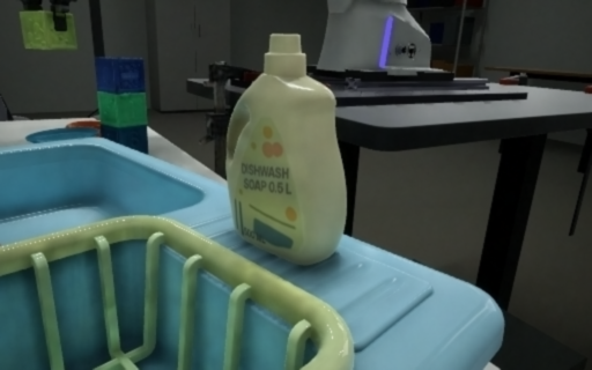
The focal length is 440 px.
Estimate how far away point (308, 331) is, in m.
0.14
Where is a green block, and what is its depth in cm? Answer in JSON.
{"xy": [134, 115], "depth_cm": 71.7}
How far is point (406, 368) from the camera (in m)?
0.13
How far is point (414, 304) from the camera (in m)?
0.16
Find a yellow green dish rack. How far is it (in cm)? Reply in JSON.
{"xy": [332, 337], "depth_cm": 12.7}
